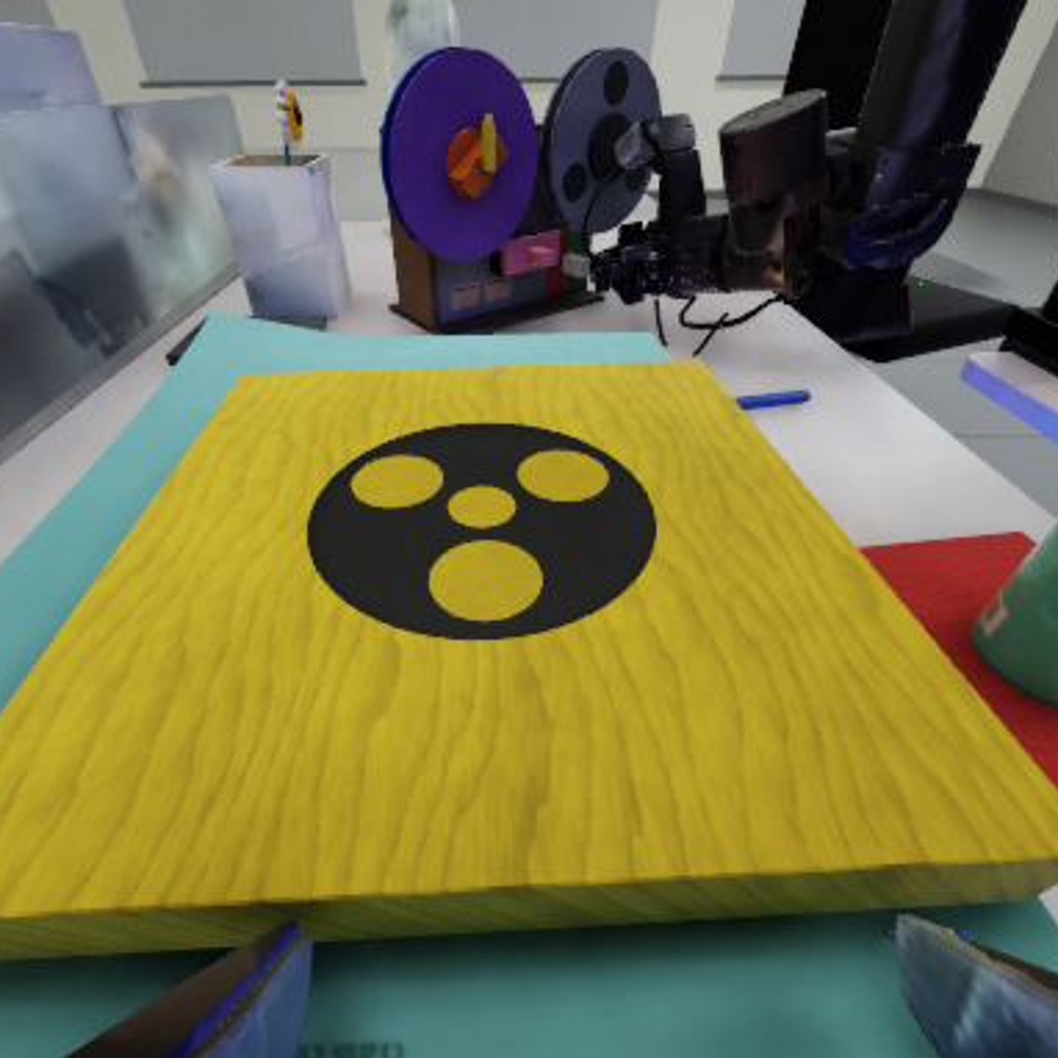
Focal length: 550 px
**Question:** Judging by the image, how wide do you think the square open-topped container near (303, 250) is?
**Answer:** About 10.1cm.

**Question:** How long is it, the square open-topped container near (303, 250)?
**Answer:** About 14.8cm.

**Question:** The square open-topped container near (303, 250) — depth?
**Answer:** About 49.1cm.

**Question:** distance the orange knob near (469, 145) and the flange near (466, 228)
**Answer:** About 5.3cm.

